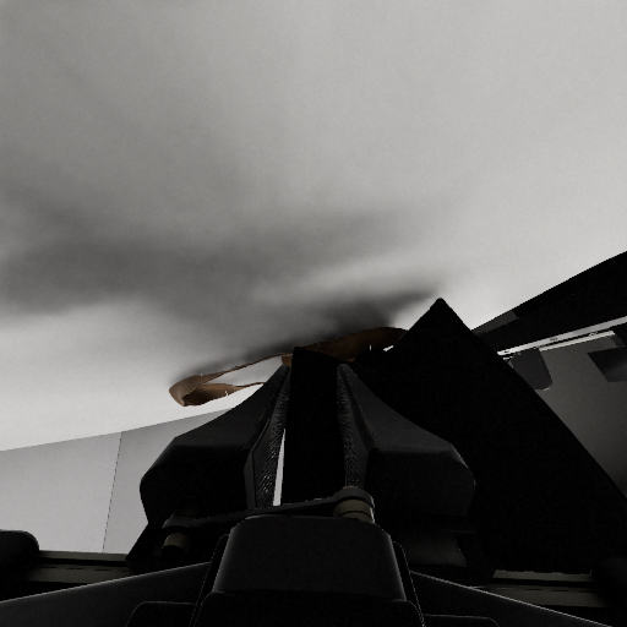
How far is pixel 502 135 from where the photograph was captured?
0.153 ft

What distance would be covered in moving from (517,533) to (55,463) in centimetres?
120.0

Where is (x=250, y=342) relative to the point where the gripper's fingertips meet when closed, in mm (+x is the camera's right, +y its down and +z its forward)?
(-45, -17, 27)

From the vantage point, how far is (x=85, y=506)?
2.394ft

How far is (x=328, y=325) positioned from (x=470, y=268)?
0.283 feet

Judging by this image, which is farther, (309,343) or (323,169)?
(309,343)

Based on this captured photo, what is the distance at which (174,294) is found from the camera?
0.077 metres

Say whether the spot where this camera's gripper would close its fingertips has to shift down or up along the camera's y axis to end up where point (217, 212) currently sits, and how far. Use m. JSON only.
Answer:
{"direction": "up", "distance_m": 0.063}

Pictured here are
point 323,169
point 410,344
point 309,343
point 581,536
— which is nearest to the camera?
point 323,169

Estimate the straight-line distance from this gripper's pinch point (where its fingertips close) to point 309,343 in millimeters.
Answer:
61

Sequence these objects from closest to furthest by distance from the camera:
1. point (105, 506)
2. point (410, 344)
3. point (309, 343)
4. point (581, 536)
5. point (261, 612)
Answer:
point (261, 612), point (581, 536), point (410, 344), point (309, 343), point (105, 506)

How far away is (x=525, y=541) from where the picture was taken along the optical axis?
0.221 ft

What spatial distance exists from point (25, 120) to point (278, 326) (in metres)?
0.105

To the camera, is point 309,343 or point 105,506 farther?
point 105,506

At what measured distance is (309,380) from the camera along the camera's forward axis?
0.113 meters

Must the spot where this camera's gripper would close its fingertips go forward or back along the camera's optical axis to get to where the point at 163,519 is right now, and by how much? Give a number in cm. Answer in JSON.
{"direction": "back", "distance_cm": 7.0}

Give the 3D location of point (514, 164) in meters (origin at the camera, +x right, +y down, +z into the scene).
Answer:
(0.054, -0.040, 0.054)

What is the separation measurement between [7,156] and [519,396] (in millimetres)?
171

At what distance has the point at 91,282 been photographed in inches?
2.49

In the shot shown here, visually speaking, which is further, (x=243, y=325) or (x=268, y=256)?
(x=243, y=325)

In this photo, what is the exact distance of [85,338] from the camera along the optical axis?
3.71 inches

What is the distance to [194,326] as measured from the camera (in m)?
0.104

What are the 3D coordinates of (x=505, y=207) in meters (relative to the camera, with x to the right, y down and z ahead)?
(0.065, -0.036, 0.069)

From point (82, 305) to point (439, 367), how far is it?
0.158m

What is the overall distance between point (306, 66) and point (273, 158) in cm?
1.4

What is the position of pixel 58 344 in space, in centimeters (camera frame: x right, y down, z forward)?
(-11.9, 1.5, 9.5)

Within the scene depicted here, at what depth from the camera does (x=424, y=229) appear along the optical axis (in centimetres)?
7.1
